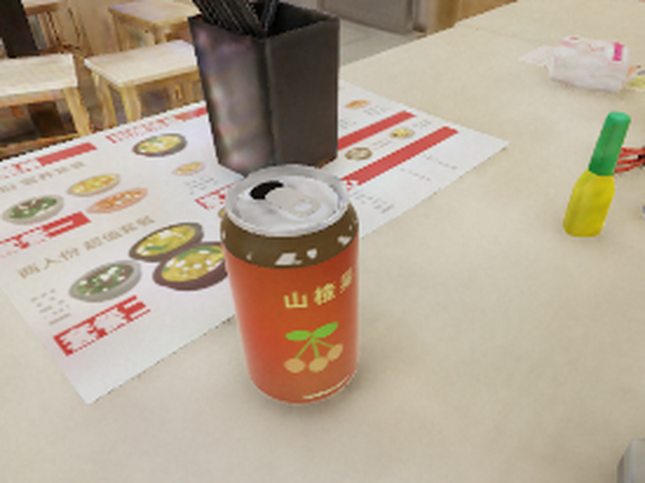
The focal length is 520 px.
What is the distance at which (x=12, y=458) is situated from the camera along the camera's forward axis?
0.888ft

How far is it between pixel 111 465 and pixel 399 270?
7.96 inches

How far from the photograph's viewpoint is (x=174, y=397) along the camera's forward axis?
11.50 inches

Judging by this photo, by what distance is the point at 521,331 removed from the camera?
315 mm

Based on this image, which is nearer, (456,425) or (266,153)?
(456,425)

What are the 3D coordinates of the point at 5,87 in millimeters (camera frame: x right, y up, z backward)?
(-804, 406, -1453)

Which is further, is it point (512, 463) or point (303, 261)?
point (512, 463)

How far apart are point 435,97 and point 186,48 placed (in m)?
1.324

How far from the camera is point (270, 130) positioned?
41.0 cm

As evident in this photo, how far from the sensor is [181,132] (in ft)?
1.781

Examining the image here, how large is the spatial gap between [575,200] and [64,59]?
1.649 m

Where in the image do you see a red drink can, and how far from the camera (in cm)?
(301, 310), 23.3 cm

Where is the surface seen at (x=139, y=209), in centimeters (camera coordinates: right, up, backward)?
(-14.0, 2.7, -43.3)

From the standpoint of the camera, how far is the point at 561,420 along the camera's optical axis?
0.265 meters

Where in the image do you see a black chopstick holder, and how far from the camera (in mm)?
[294,69], 397 mm

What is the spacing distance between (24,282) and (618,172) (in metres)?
0.489

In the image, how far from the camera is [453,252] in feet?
1.244

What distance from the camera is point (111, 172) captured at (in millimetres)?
481

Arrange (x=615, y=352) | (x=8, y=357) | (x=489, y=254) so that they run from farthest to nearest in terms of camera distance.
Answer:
(x=489, y=254) → (x=8, y=357) → (x=615, y=352)
